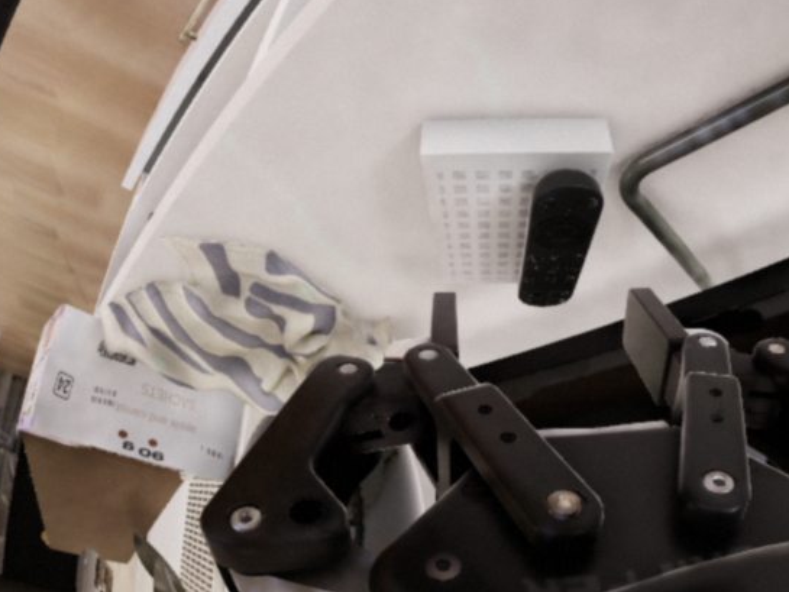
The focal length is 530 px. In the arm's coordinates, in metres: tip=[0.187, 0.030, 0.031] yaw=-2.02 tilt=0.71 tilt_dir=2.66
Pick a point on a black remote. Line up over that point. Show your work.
Black remote: at (568, 197)
Going straight down, the gripper lands at: (525, 93)
Gap right in the picture ≈ 0.020 m
Gap up in the picture ≈ -0.027 m
Picture right, in the arm's axes = (cos(yaw), sin(yaw)) = (cos(-2.02), sin(-2.02)) = (-0.434, -0.901)
Picture up, in the arm's axes = (-sin(yaw), cos(yaw)) = (0.901, -0.434)
Move = gap right × picture right + gap up × picture up = 0.020 × (-0.434, -0.901) + (-0.027) × (0.901, -0.434) = (-0.033, -0.006) m
Goal = tip + move = (0.187, 0.030) + (-0.033, -0.006) = (0.154, 0.024) m
Distance to move = √((-0.033)² + (-0.006)²) = 0.034 m
Lined up before the move (within 0.02 m)? 0.034 ≥ 0.02, so no
